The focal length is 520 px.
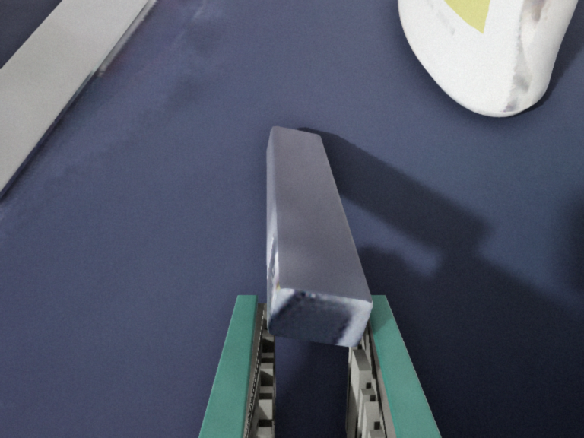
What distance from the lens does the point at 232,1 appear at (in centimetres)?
21.1

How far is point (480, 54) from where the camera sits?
0.522 feet

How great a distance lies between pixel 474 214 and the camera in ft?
0.521

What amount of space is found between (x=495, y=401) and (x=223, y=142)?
110mm

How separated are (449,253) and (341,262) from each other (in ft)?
0.231

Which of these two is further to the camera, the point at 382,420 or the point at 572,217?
the point at 572,217

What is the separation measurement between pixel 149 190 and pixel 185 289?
36 mm

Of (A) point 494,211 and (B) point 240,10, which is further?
(B) point 240,10

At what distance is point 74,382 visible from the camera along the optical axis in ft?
0.432

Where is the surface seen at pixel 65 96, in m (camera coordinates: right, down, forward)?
(-0.077, -0.042, 0.179)

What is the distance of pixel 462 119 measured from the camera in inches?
7.03

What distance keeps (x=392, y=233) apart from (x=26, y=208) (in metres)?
0.111

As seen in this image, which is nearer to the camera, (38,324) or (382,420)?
(382,420)

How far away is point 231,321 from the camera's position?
95 mm

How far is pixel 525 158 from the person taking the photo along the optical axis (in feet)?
0.558

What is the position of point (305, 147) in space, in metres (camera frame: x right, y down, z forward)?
(0.004, -0.020, 0.148)

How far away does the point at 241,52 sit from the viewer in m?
0.195
